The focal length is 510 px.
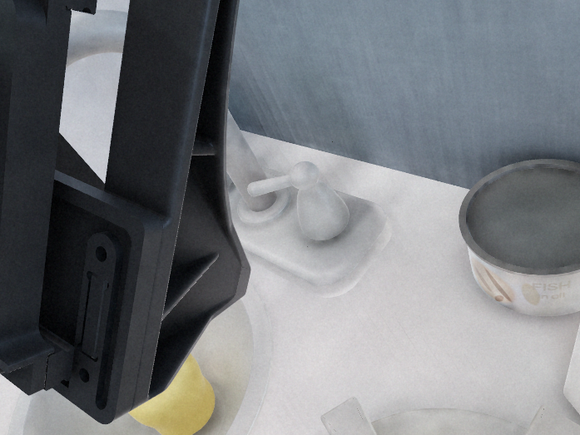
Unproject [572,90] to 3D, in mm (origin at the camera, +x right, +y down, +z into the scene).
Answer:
(110, -49, 200)

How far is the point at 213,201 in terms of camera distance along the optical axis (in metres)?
0.144

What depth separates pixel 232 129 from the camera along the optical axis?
0.269 m

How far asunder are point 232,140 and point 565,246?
164 mm

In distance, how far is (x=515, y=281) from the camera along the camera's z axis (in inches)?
8.12

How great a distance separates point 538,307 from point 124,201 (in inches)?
7.03

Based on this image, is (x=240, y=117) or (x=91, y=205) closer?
(x=91, y=205)

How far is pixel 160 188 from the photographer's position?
0.105 m

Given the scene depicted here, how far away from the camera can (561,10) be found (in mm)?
180

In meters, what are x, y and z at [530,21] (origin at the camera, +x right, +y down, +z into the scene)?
(0.089, -0.072, 0.191)

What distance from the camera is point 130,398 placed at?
4.48 inches

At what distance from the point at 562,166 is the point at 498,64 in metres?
0.054

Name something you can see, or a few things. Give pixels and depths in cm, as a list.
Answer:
- tap handle (320, 216): 26.7 cm
- can (542, 249): 20.3 cm

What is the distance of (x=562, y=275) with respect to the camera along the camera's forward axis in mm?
192

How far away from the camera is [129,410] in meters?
0.116

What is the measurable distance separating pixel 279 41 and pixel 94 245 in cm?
22.3

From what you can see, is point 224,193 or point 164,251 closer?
point 164,251

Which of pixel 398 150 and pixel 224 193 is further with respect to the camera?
pixel 398 150
